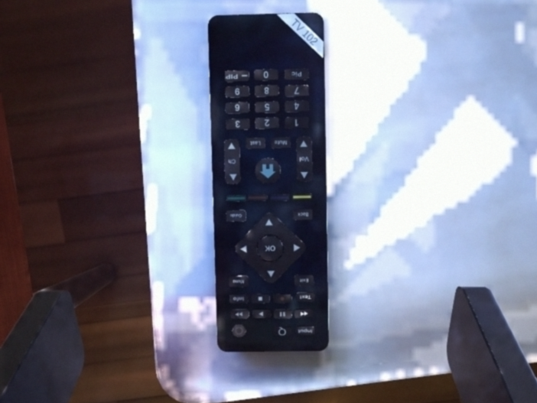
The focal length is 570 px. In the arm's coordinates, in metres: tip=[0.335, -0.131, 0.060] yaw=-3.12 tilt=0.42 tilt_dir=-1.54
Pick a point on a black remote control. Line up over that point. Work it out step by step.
Black remote control: at (288, 49)
Going straight down, the gripper lands at: (282, 225)
Gap right in the image ≈ 0.004 m
Gap up in the image ≈ 0.082 m
Image right, in the arm's axes = (cos(yaw), sin(yaw)) = (cos(-3.12), sin(-3.12)) = (-1.000, -0.022)
Image up, in the arm's axes = (-sin(yaw), cos(yaw)) = (0.022, -1.000)
Move = gap right * image right + gap up * image up = 0.004 * (-1.000, -0.022) + 0.082 * (0.022, -1.000) = (-0.002, -0.082) m
New position = tip + move = (0.335, -0.131) + (-0.002, -0.082) = (0.333, -0.213) m
Length of the move = sqrt((-0.002)^2 + (-0.082)^2) = 0.082 m
Already lined up (within 0.02 m)? 0.082 >= 0.02, so no
